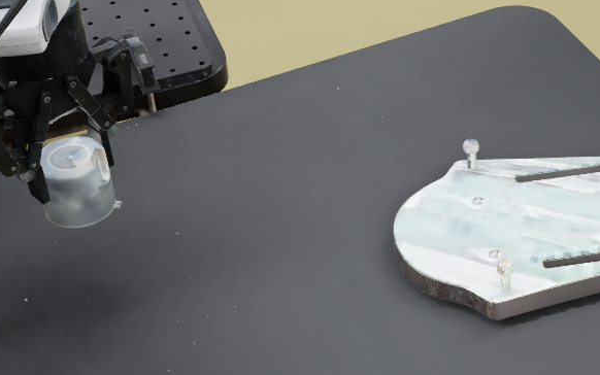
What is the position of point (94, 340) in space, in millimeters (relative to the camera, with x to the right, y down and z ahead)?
(-168, 125, 1273)

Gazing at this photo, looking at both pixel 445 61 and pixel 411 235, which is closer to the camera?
pixel 411 235

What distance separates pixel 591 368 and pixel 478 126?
0.324m

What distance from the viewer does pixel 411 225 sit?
1314 millimetres

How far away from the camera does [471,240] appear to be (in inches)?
50.85

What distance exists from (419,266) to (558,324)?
123 millimetres

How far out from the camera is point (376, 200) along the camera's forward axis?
1376 mm

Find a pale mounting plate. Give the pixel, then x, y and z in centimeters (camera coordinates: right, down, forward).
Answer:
[582, 213], at (23.8, 2.2, 130.4)

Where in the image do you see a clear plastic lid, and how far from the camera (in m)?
(72,175), 1.238 m

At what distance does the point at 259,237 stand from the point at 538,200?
0.797ft

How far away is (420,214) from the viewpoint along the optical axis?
1.324m

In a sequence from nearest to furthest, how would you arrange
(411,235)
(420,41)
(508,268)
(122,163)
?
(508,268)
(411,235)
(122,163)
(420,41)

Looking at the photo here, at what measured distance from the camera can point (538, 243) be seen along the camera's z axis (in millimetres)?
1280

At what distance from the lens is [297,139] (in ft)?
4.780

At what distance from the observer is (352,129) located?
1.461 metres

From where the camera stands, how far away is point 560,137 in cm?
142.0

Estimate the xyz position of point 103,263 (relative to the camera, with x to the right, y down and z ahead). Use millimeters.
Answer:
(-169, 65, 1347)

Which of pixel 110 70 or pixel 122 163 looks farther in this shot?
pixel 122 163

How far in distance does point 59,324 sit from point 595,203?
18.12 inches
